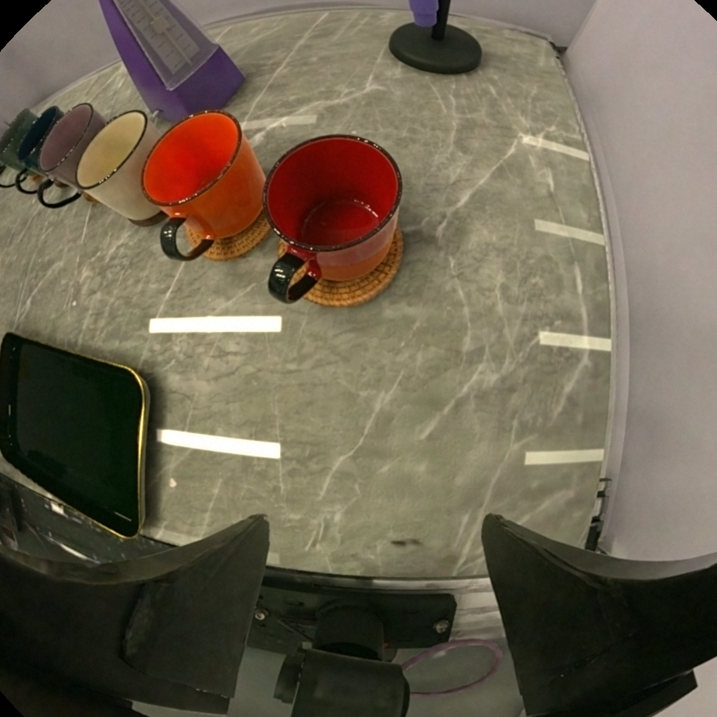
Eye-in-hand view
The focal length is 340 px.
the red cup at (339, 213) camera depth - 27.2 centimeters
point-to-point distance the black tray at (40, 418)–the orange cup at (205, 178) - 36.0 centimeters
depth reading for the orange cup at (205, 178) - 27.8 centimeters
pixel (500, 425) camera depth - 27.3 centimeters
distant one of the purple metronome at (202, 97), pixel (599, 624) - the purple metronome at (202, 97)
